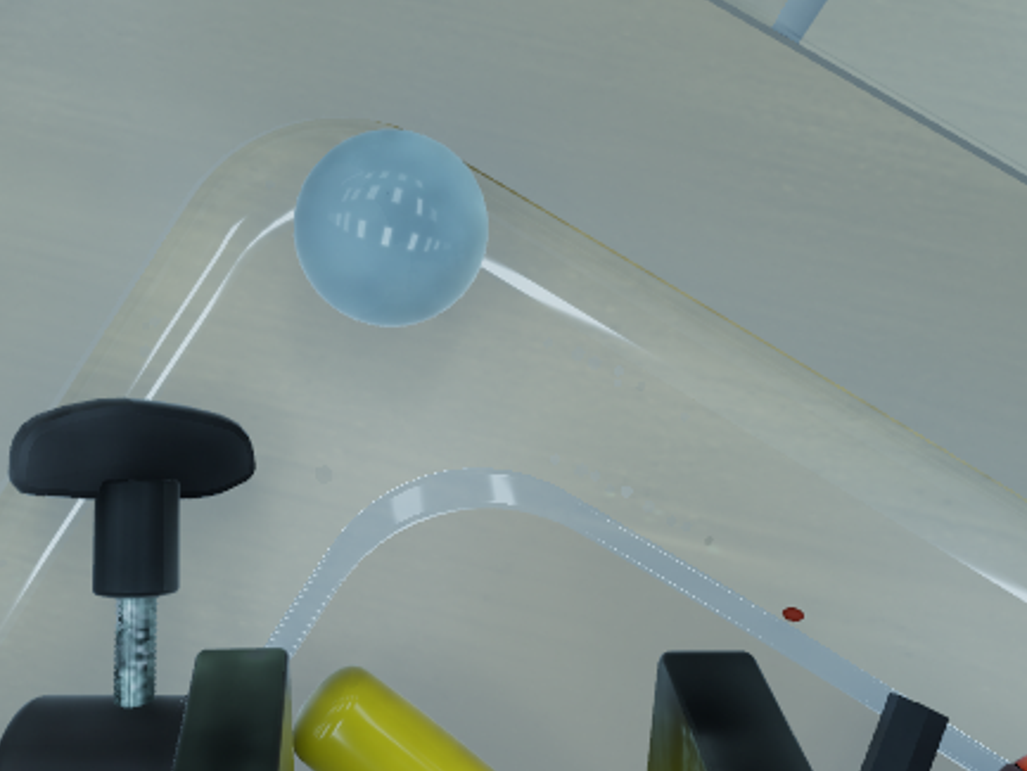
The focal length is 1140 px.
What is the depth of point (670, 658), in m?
0.088
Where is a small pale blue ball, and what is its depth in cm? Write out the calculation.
Pixel: (375, 207)
Opposite edges: (391, 128), (391, 327)
Apparent size = 327 - 128 = 199 px
True size: about 2.4 cm
Distance from the camera = focal length * true size / apparent size = 1140 * 2.4 / 199 = 13.7 cm
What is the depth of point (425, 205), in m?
0.130
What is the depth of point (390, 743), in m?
0.138
